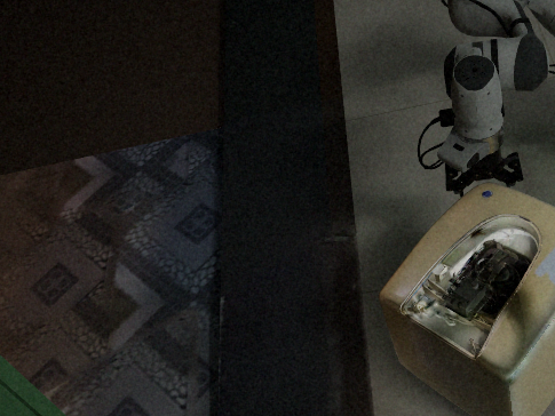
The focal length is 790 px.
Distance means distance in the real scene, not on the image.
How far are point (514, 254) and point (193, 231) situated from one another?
1.030 metres

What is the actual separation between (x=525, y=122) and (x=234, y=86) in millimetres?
924

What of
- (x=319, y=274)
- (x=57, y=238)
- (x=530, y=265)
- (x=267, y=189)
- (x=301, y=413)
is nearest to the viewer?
(x=530, y=265)

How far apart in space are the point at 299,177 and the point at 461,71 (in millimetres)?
889

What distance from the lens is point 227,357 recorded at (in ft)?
6.142

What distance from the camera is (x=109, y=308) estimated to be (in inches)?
84.76

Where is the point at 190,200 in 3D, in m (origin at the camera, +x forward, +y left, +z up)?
(2.331, 0.255, 0.022)

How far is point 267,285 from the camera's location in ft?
6.481

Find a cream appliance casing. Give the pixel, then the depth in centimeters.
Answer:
[507,333], 134.9 centimeters

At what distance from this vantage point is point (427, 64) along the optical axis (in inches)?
91.71

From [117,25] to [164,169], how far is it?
872mm

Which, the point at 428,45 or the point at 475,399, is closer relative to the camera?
the point at 475,399

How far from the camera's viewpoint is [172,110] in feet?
8.610

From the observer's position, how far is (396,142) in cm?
216.2

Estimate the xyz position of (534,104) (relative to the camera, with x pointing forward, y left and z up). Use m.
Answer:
(2.111, -0.695, 0.280)

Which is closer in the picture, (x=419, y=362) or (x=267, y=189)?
(x=419, y=362)

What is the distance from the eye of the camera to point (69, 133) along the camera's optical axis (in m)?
2.696

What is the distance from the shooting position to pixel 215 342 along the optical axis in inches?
78.14
